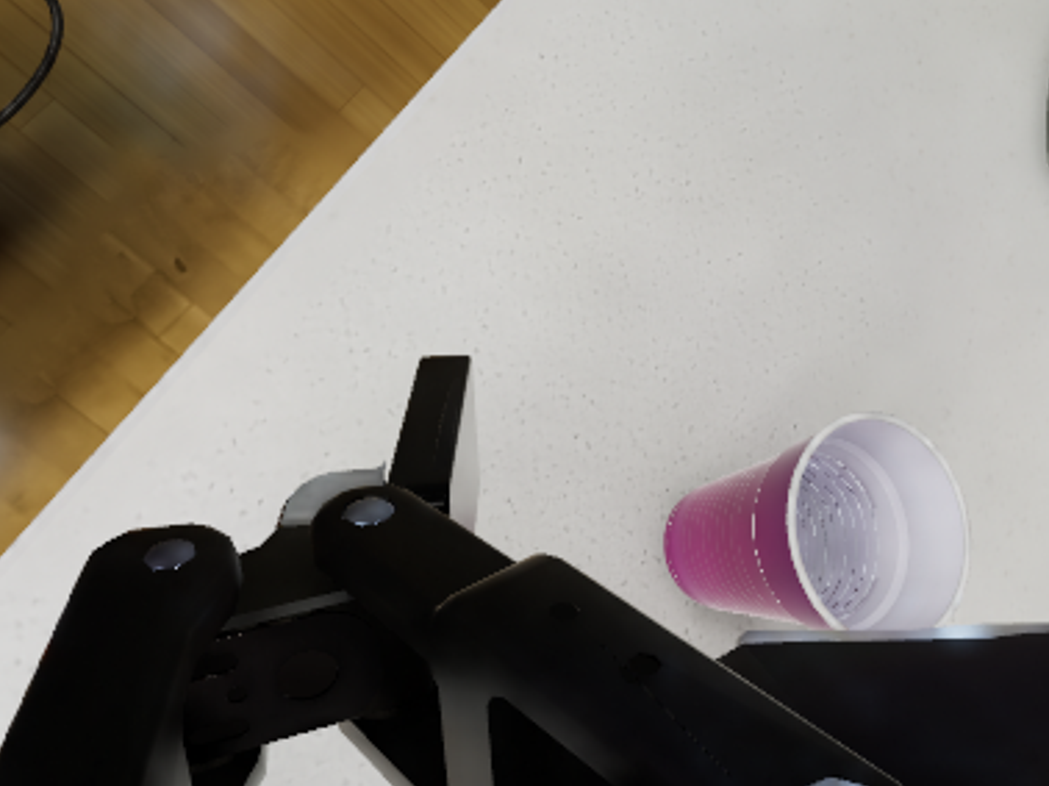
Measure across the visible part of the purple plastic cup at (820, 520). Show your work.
Actual size ≈ 13.2 cm
Endpoints: (666, 520), (967, 520)
Size in the image = 967 - 666 = 301 px
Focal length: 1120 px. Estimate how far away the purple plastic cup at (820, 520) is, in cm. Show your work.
Distance = focal length * actual size / size in the image = 1120 * 13.2 / 301 = 49.1 cm
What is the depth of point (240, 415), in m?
0.45
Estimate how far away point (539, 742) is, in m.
0.10
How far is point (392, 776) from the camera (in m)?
0.11
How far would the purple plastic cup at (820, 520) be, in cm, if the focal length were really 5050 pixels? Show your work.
Distance = focal length * actual size / size in the image = 5050 * 13.2 / 301 = 221.5 cm
